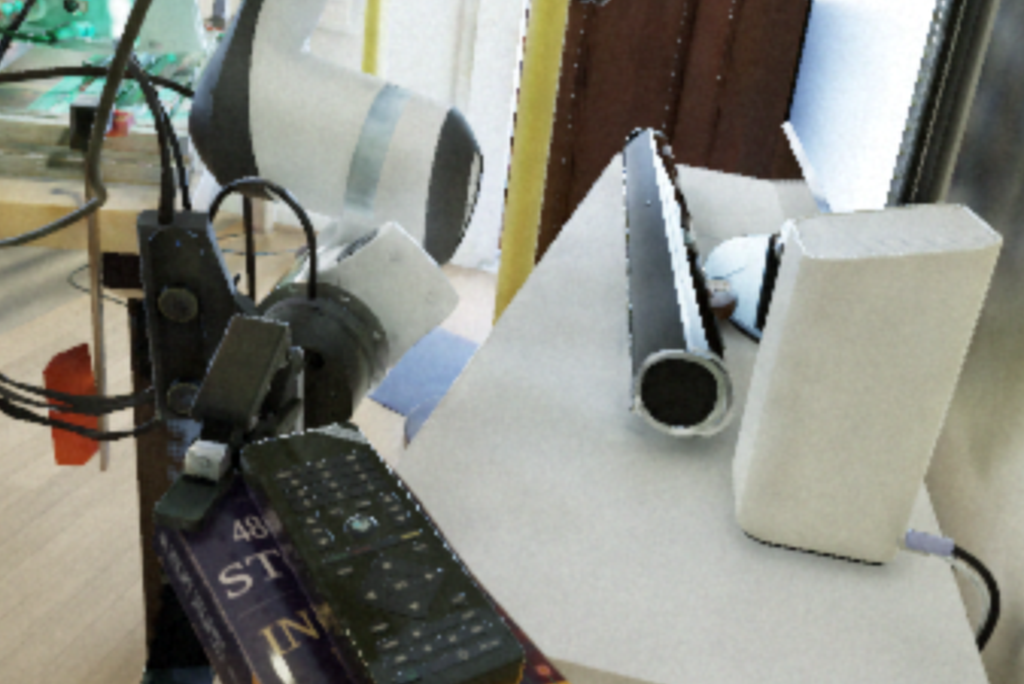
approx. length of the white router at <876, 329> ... 222 millimeters.
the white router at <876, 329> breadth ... 122 millimeters.
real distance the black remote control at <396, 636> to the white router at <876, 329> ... 320 millimeters.
